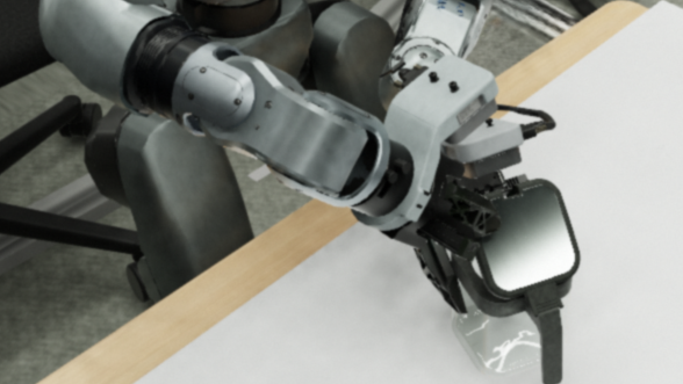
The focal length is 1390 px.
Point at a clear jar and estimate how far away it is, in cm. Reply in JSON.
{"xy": [513, 304], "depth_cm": 97.1}
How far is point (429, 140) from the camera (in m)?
0.853
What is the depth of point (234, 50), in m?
0.862
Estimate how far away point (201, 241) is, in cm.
120.0
